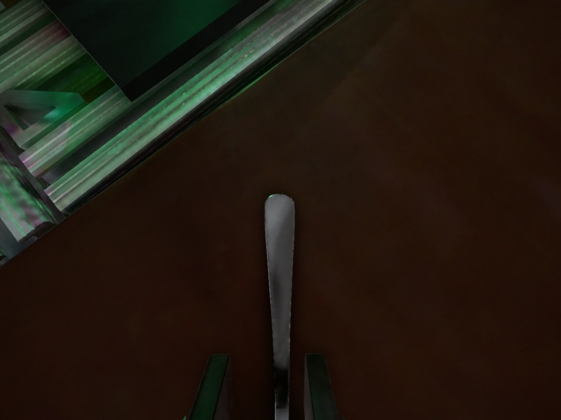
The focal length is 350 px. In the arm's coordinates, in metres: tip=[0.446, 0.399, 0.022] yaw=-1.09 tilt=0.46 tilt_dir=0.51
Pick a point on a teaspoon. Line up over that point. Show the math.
Teaspoon: pixel (275, 216)
Going straight down, the gripper lands at: (269, 363)
Error right in the picture ≈ 0.001 m
Error up in the picture ≈ 0.059 m
Picture right, in the arm's axes = (cos(yaw), sin(yaw)) = (cos(-1.09), sin(-1.09)) = (0.462, -0.887)
Picture up, in the arm's axes = (-sin(yaw), cos(yaw)) = (0.887, 0.462)
Move = error right × picture right + error up × picture up = 0.001 × (0.462, -0.887) + 0.059 × (0.887, 0.462) = (0.053, 0.026) m
Target = tip + move = (0.446, 0.399) + (0.053, 0.026) = (0.499, 0.425) m
Length of the move = √(0.053² + 0.026²) = 0.059 m
Already lined up (within 0.02 m)? 0.059 ≥ 0.02, so no
